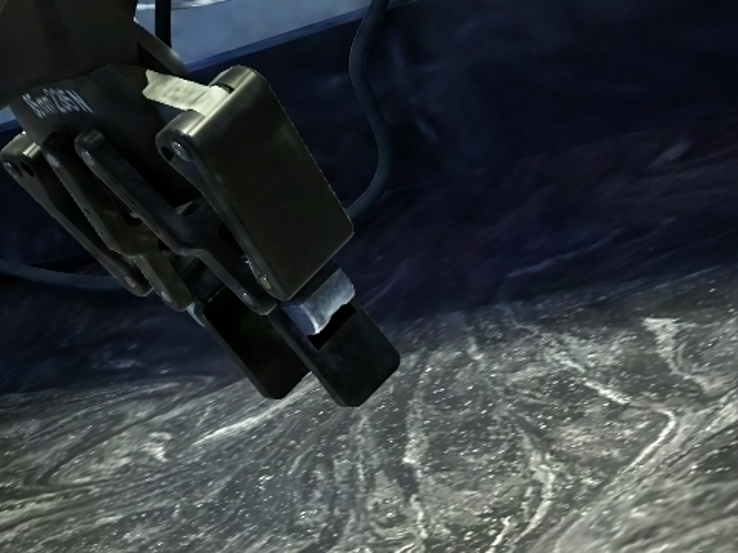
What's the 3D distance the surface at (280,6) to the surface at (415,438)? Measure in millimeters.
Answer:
approximately 430 mm
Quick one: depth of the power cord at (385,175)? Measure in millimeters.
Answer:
approximately 1355 mm
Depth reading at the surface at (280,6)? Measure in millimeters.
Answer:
approximately 1404 mm
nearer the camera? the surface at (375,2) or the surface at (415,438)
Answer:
the surface at (415,438)
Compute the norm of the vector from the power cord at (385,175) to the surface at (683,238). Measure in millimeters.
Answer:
approximately 295 mm
